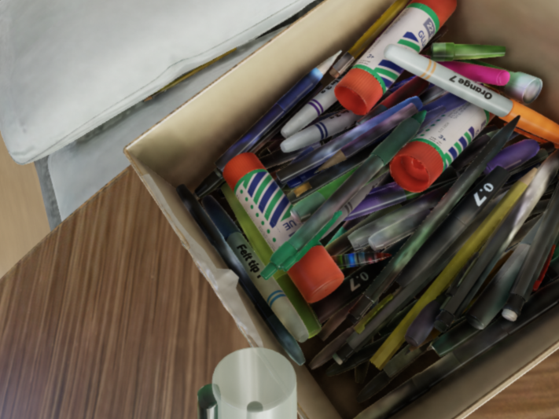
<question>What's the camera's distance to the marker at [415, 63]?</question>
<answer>266 mm</answer>
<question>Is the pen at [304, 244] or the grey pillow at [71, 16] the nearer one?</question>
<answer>the pen</answer>
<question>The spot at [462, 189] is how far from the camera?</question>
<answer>269 mm</answer>
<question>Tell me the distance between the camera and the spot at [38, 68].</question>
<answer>663 mm</answer>
